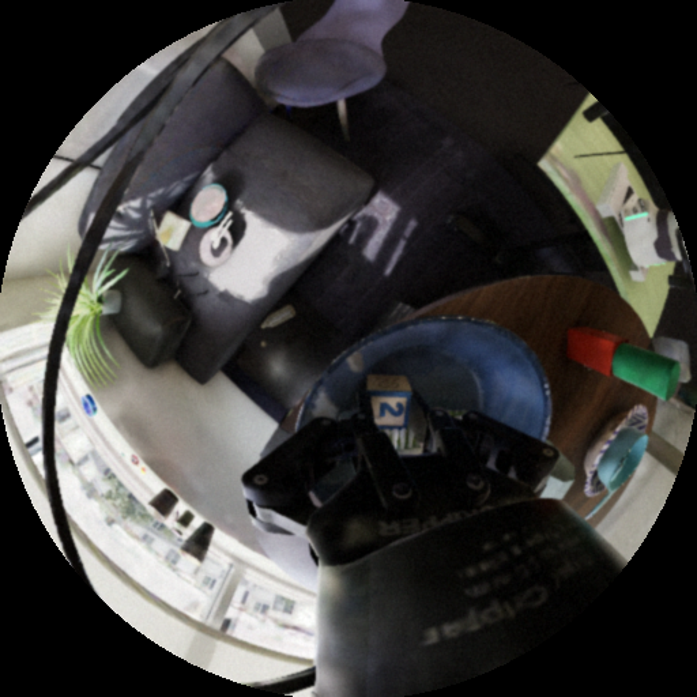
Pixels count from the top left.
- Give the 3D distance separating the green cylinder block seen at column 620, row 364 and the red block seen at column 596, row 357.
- about 2.8 centimeters
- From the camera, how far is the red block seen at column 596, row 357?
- about 12.8 centimeters
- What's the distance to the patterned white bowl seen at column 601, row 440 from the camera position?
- about 17.2 centimeters
